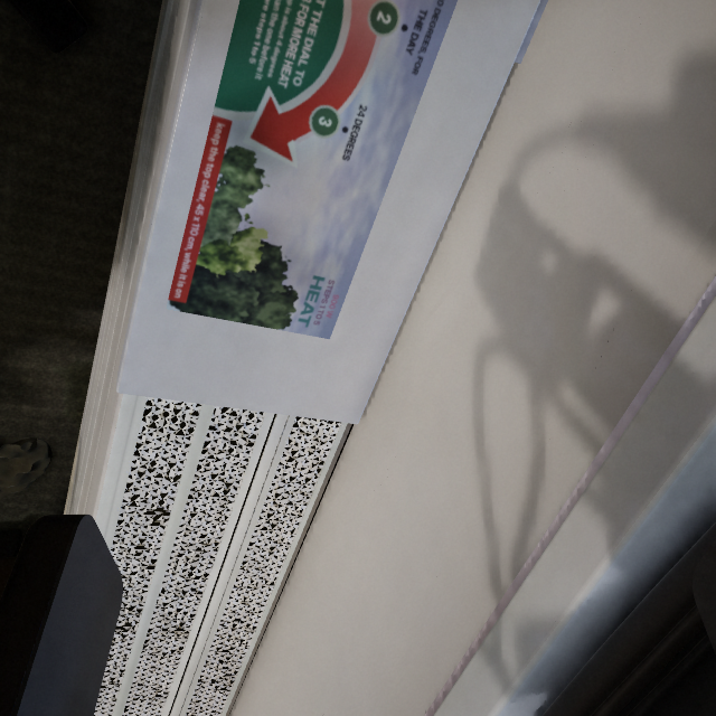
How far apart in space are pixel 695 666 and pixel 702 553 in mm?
26

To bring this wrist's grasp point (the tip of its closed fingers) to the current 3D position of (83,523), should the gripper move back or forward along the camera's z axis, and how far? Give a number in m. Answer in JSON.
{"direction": "back", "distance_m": 0.018}

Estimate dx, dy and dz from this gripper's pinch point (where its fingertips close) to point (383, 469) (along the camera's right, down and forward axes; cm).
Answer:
(0.5, 3.7, 21.0)

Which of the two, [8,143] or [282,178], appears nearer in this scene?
[282,178]

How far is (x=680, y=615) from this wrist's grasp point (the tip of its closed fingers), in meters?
0.10

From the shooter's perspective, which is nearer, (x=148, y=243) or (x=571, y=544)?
(x=571, y=544)

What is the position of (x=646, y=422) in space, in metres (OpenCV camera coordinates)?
(0.072, 0.016, 0.159)

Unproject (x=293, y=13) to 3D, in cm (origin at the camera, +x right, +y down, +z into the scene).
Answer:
(-2.3, -12.3, 22.8)

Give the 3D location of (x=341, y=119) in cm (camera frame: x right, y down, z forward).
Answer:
(-0.6, -9.4, 25.2)

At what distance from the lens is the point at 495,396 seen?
24.1 cm

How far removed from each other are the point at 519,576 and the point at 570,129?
155mm

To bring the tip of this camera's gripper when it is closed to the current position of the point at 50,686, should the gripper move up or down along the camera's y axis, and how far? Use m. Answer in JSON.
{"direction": "down", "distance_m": 0.021}

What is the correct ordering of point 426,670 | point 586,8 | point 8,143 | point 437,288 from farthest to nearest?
point 8,143 → point 437,288 → point 426,670 → point 586,8

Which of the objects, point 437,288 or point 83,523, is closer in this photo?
point 83,523

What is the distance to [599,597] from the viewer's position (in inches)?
6.73

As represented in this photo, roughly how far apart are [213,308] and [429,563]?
0.14 m

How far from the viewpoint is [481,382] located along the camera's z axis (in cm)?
25.0

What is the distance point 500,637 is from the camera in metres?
0.20

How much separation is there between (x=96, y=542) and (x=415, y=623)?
20.5 cm

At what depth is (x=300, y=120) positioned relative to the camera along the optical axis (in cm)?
24.8

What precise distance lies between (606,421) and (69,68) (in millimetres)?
784

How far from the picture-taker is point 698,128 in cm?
17.7

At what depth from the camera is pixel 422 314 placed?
302 mm

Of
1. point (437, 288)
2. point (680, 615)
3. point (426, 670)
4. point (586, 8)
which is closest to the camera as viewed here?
point (680, 615)

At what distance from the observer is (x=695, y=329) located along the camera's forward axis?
15.0cm

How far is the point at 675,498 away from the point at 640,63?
0.14 meters

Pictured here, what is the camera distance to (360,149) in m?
0.26
